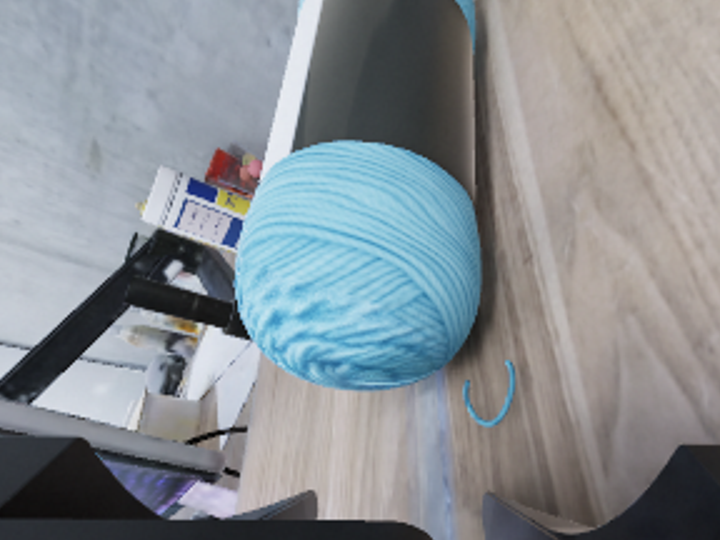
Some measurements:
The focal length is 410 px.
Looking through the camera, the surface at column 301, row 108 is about 18.8 cm away.
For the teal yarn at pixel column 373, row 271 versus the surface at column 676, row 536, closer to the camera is the surface at column 676, row 536.
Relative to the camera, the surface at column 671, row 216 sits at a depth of 12.4 cm.
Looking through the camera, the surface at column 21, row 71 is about 93.2 cm away.
